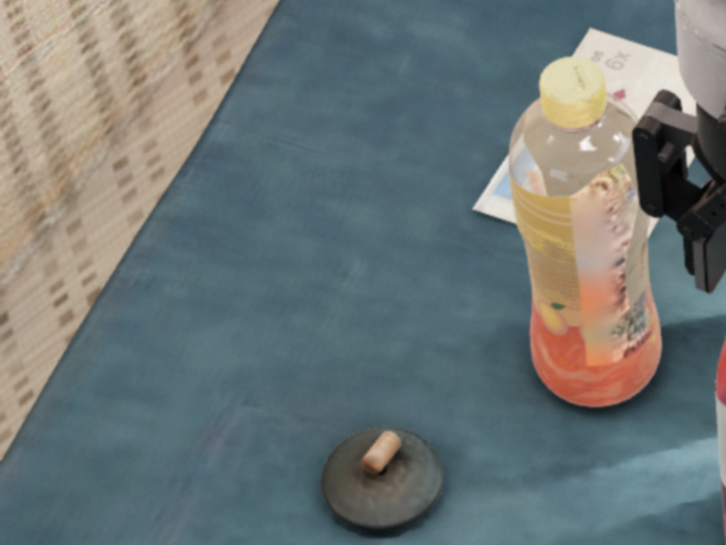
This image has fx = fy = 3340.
<question>Across, is the round dark grey lid @ [356, 491] bigger than 0.035 metres?</question>
<answer>Yes.</answer>
<question>Estimate depth: the fruit drink bottle @ [584, 297].</question>
<answer>Approx. 1.6 metres.</answer>
